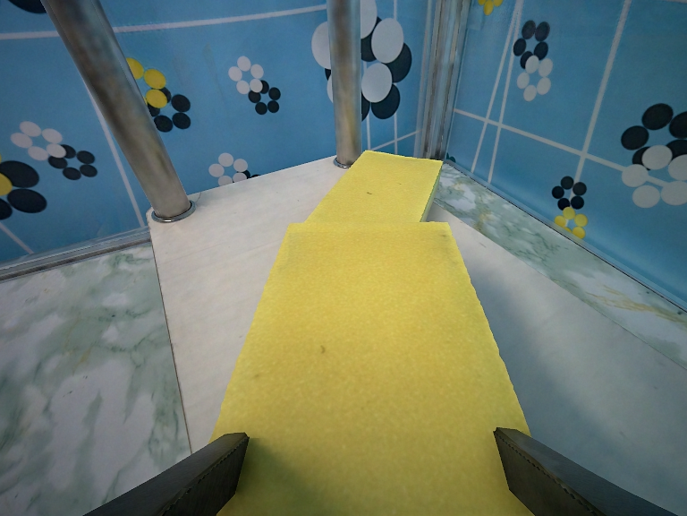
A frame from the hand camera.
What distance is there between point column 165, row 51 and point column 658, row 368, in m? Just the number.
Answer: 0.444
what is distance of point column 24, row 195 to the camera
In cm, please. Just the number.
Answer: 34.4
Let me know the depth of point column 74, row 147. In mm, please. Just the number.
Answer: 335
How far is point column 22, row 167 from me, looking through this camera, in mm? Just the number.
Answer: 330
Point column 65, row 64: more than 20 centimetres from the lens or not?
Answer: yes
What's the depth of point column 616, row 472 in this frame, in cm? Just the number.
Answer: 10.4
